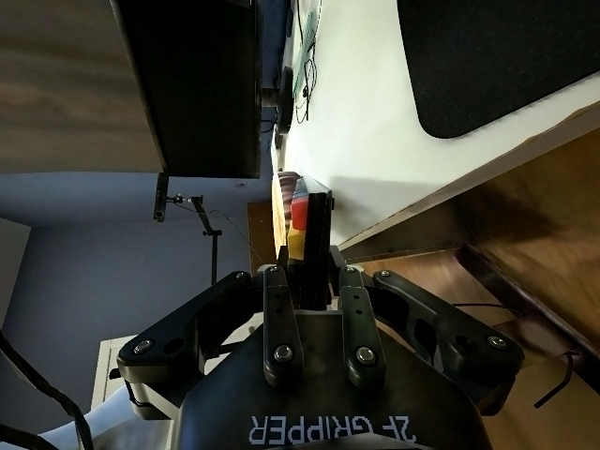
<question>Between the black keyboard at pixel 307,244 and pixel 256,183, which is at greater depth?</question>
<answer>pixel 256,183</answer>
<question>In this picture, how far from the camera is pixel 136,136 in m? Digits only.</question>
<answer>0.902</answer>
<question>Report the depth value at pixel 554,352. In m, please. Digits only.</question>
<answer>0.472</answer>
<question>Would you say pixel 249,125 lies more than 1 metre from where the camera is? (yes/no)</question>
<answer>No.</answer>
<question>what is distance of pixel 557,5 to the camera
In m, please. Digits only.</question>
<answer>0.101</answer>
